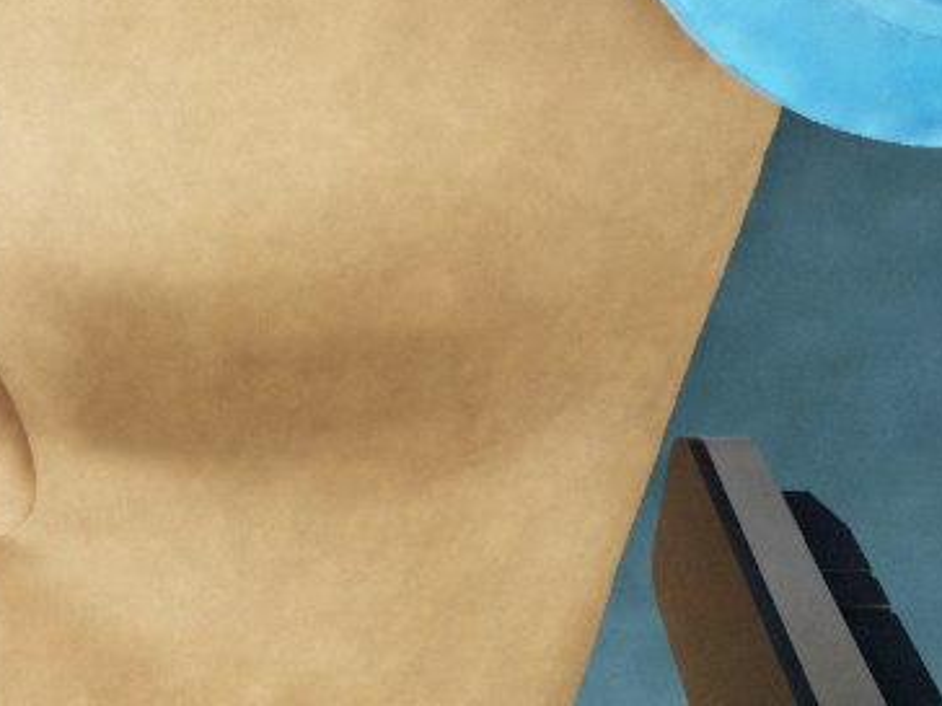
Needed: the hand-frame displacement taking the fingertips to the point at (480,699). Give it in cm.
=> right: 2.9, down: 5.6 and forward: 1.4
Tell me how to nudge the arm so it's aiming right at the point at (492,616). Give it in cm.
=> right: 3.1 and down: 4.2
